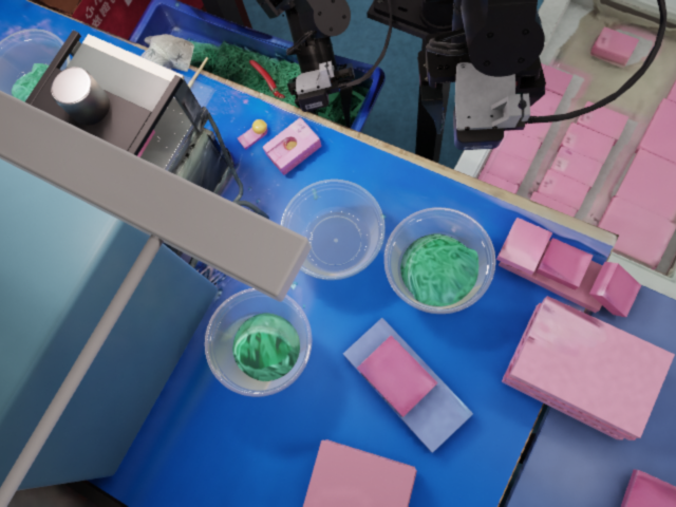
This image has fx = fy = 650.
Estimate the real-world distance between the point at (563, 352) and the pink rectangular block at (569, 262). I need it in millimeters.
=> 130 mm
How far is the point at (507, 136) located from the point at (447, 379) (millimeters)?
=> 464 mm
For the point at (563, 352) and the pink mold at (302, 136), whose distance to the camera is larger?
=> The pink mold at (302, 136)
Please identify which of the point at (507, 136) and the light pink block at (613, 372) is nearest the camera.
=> The light pink block at (613, 372)
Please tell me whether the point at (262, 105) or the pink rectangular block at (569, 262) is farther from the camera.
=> The point at (262, 105)
